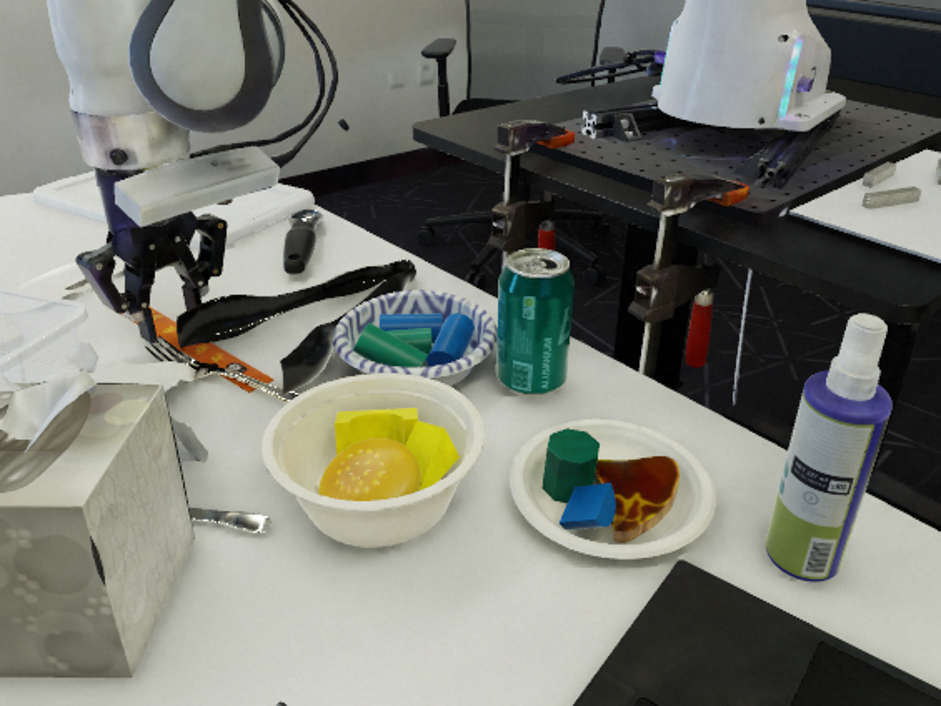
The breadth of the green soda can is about 6.3cm.
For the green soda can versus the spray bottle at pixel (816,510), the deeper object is the green soda can.
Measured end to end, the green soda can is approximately 12.9cm.
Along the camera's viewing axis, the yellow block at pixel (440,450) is 57.0cm out.
